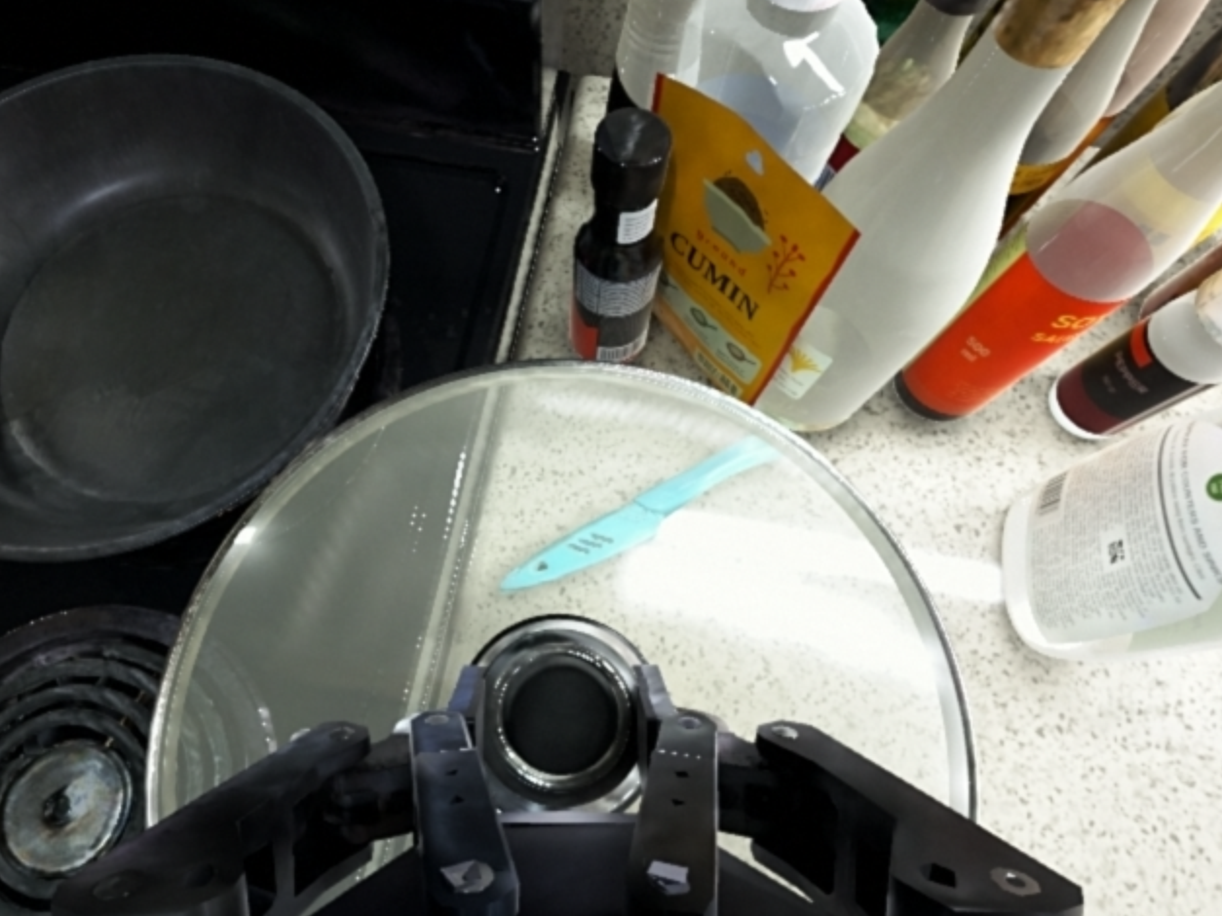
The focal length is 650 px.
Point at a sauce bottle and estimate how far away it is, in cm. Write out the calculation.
Pixel: (1102, 264)
Endpoints: (1071, 181), (1153, 279)
Size in pixels = sqrt((1153 - 1071)^2 + (279 - 181)^2) = 128 px
Actual size: about 5.6 cm
Depth = focal length * actual size / size in pixels = 650 * 5.6 / 128 = 28.4 cm
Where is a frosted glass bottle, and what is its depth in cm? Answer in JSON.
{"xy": [1037, 36], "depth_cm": 20.4}
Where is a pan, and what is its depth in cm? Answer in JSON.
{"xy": [209, 213], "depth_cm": 37.8}
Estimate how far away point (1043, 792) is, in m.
0.356
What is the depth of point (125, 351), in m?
0.356
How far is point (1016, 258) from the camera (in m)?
0.310
